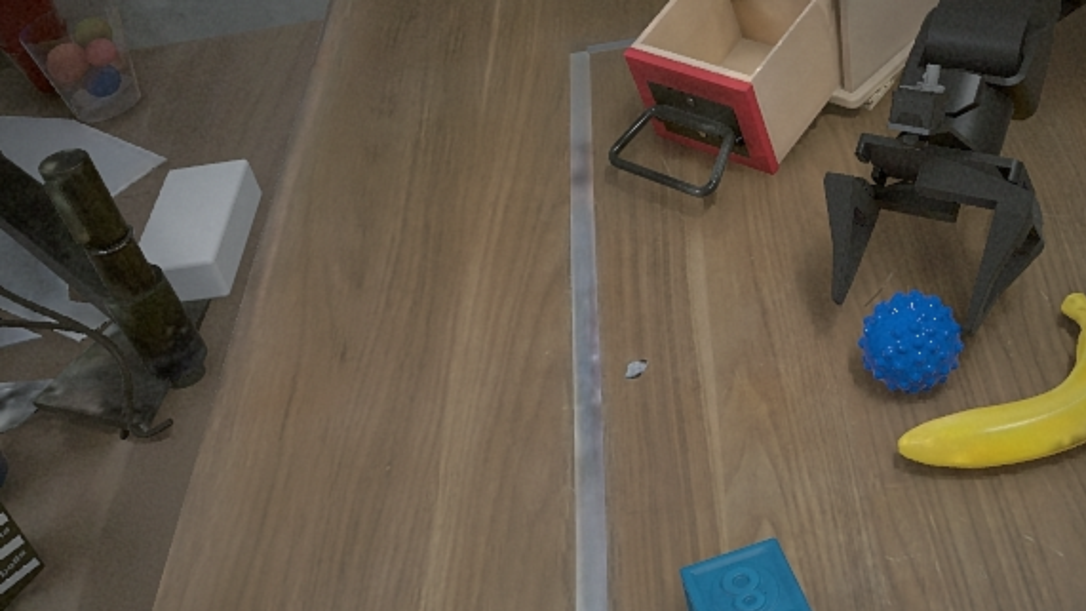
How wide must the gripper open to fit around the blue spiky ball @ <902, 339>? Reply in plain English.

My estimate is 2.3in.

Which of the clear cup @ <90, 77> or the yellow banana @ <1048, 431> is the shorter distance from the camera? Reply in plain English.

The nearer one is the yellow banana.

I want to know how far the blue spiky ball @ <902, 339> is from the camera. Reply in plain English.

About 32.1in from the camera.

